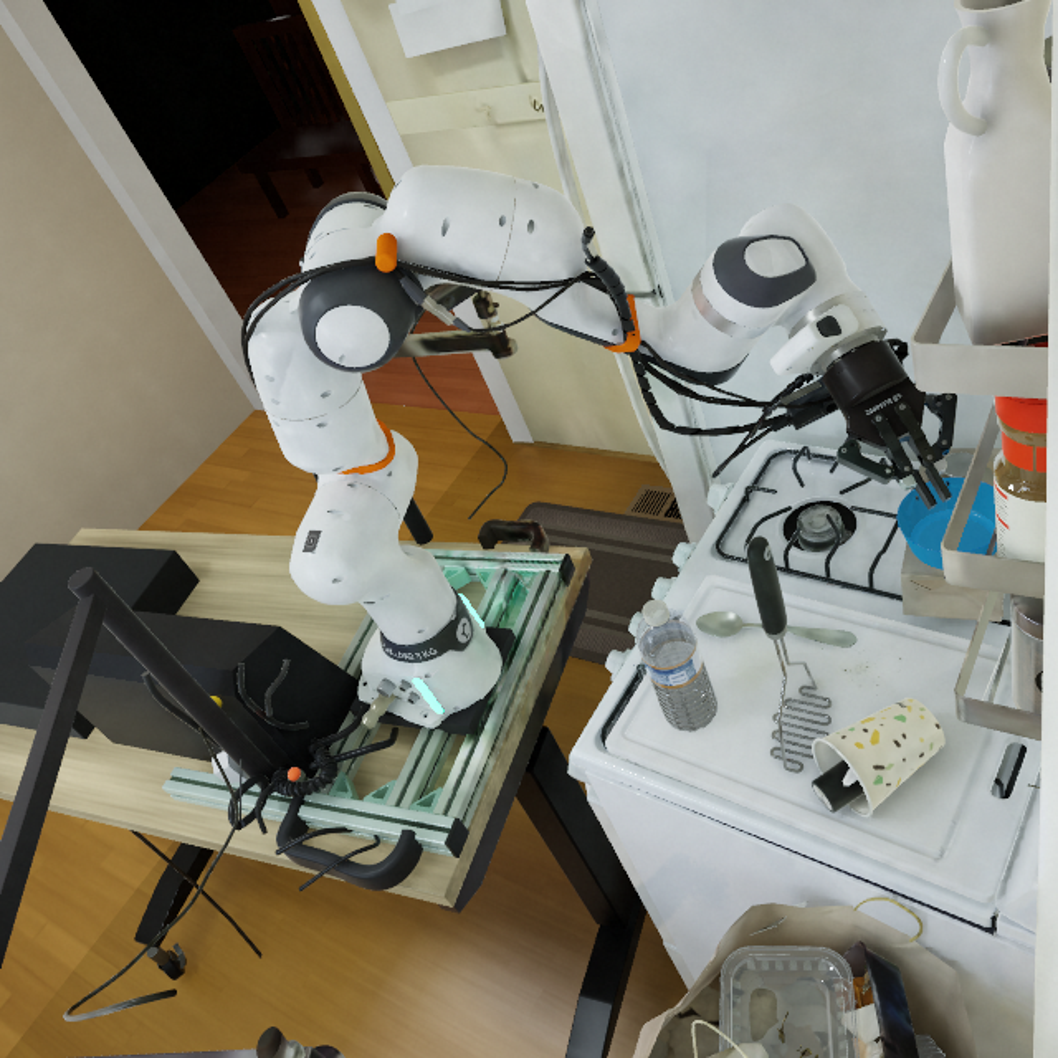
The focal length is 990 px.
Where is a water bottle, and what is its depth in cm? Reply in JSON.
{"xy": [670, 663], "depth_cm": 106.2}
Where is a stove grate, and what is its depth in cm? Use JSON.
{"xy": [792, 571], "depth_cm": 133.3}
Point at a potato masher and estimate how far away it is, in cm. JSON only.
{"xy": [757, 572], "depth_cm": 92.1}
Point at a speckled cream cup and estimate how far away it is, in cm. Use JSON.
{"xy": [888, 751], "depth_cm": 99.2}
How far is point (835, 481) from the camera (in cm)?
145.9
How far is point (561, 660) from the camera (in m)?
1.55
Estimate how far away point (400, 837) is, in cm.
127.1
